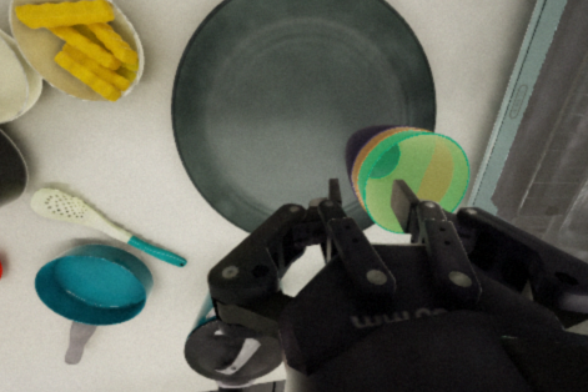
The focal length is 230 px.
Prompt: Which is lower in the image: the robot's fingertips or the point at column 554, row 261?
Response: the point at column 554, row 261

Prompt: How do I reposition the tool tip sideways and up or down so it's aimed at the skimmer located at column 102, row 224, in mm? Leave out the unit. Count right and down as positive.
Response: (-280, 75)

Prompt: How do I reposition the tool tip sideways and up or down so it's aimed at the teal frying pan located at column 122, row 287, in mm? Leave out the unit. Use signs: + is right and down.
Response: (-294, 175)

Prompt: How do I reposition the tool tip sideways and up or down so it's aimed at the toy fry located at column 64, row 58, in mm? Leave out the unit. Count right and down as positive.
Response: (-235, -89)

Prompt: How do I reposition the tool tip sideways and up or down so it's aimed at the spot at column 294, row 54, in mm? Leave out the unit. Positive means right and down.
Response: (-60, -96)

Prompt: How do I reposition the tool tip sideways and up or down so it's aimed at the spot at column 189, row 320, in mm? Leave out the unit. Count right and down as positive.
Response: (-230, 253)

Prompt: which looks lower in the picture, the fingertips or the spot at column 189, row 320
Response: the spot at column 189, row 320

